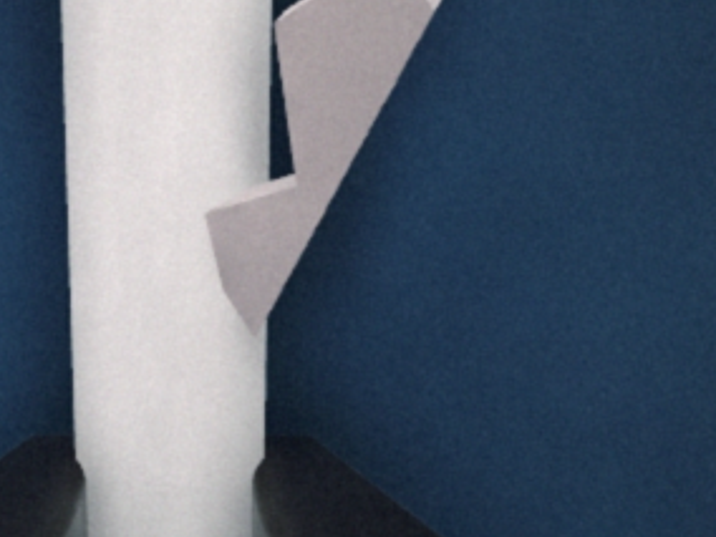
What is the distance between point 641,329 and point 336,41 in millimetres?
46

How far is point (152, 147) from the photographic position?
7.2 centimetres

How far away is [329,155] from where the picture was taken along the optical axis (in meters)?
0.07

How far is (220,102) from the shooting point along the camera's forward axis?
72 mm

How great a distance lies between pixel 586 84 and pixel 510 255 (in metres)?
0.01

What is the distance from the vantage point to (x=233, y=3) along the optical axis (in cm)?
7.1

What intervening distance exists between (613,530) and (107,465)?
0.156 feet

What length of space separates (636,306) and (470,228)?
0.01m

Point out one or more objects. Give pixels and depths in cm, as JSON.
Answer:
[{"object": "white marker", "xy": [182, 313], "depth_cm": 7.5}]

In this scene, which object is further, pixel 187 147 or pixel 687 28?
pixel 687 28

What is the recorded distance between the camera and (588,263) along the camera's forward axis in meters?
0.10

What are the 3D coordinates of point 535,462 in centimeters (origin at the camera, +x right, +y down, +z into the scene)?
(1.3, 1.5, 10.9)

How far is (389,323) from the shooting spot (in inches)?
4.06

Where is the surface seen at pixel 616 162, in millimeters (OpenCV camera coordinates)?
(18, -7, 101)

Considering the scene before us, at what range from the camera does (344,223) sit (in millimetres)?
100

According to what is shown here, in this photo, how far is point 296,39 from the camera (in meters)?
0.07

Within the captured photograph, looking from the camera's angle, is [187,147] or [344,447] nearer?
[187,147]
